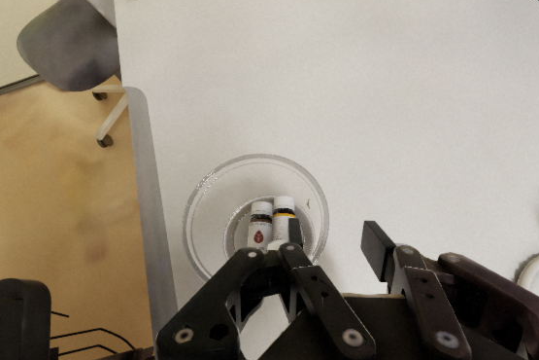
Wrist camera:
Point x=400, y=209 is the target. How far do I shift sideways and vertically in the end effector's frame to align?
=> right: 0.091 meters, down: 0.019 meters
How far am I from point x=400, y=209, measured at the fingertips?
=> 0.130 meters
